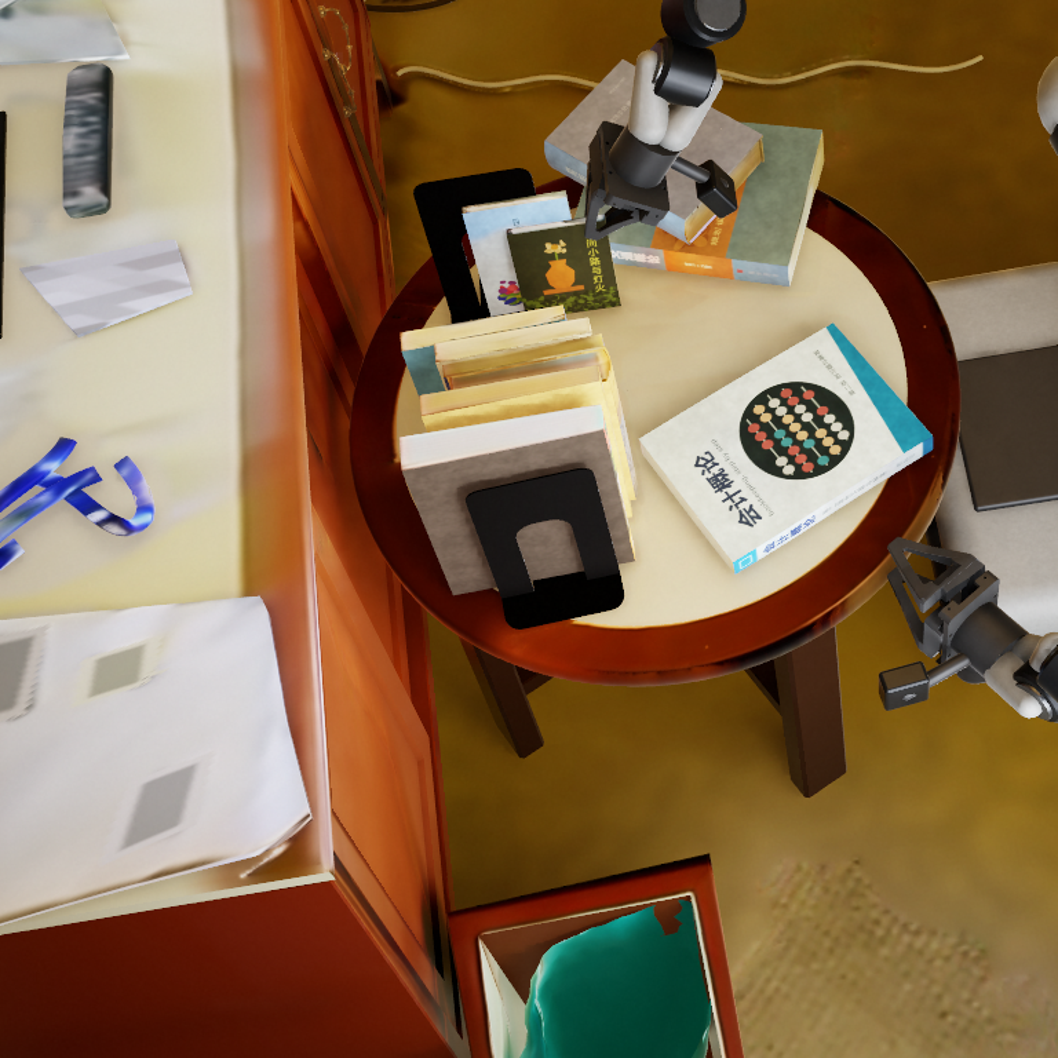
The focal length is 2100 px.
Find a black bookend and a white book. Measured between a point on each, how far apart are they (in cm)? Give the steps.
Black bookend: pixel (515, 586), depth ≈ 200.8 cm
White book: pixel (751, 502), depth ≈ 200.6 cm
Gap across the image ≈ 23.9 cm
Depth gap = 200.8 − 200.6 = 0.2 cm
Total distance = √(gap across the image² + depth gap²) = √(23.9² + 0.2²) = 23.9 cm
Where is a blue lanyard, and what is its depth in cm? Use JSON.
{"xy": [145, 504], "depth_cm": 178.6}
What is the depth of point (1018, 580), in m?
2.288
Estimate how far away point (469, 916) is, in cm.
207.4
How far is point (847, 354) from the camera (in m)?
2.068
